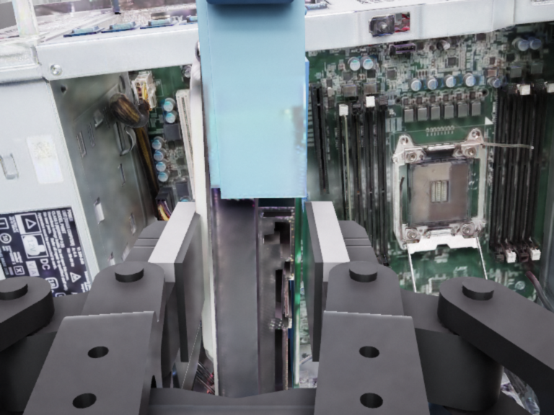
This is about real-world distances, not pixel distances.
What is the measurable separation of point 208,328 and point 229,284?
0.053 ft

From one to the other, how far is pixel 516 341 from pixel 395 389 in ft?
0.09

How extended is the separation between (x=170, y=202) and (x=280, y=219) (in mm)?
352

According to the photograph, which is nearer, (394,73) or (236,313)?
(236,313)

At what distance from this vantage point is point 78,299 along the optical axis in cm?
10.2

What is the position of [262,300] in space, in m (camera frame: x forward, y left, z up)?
(0.132, 0.003, -0.022)

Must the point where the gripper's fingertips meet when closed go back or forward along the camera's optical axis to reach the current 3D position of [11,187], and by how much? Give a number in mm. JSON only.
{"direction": "forward", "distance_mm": 175}

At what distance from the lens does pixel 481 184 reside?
0.47 meters

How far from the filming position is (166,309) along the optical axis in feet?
0.33

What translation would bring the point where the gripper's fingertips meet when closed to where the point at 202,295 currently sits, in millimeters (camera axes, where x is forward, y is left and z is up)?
(-5, 12, -10)

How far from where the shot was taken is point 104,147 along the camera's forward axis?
0.37 m

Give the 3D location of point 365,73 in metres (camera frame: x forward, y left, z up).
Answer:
(0.436, -0.067, 0.102)

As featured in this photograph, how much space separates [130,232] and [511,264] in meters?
0.33

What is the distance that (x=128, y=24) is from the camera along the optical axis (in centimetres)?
30.1

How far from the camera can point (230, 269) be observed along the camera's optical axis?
13.0 cm

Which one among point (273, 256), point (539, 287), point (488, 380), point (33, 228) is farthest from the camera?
point (539, 287)

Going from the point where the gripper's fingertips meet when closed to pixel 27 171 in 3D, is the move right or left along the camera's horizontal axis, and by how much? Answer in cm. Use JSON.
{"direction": "left", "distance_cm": 13.0}

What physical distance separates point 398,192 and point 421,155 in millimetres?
37

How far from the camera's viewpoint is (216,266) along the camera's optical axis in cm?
13.0

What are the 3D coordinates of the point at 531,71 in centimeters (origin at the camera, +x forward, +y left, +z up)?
(43.2, -19.2, 10.2)

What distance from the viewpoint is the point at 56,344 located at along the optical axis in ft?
0.24

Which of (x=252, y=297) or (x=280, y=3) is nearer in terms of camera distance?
(x=280, y=3)

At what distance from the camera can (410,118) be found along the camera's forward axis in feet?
1.46

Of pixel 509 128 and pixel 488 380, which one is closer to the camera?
pixel 488 380

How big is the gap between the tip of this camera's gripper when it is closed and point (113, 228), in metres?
0.26

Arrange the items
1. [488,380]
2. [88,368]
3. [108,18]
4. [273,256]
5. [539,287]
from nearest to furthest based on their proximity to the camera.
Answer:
[88,368], [488,380], [273,256], [108,18], [539,287]
